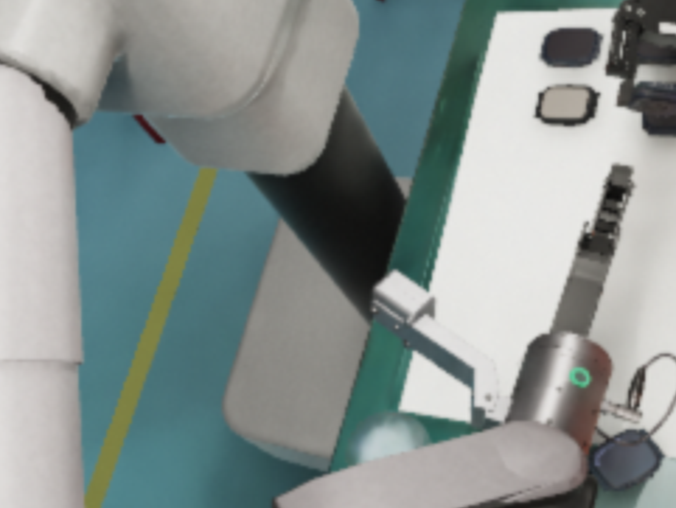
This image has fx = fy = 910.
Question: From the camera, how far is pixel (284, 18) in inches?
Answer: The distance from the camera to pixel (284, 18) is 26.2in.

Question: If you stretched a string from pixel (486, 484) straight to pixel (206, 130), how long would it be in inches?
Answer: The estimated distance from pixel (206, 130) to pixel (486, 484) is 14.8in.

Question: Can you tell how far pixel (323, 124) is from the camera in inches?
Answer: The photo places pixel (323, 124) at a depth of 31.4in.

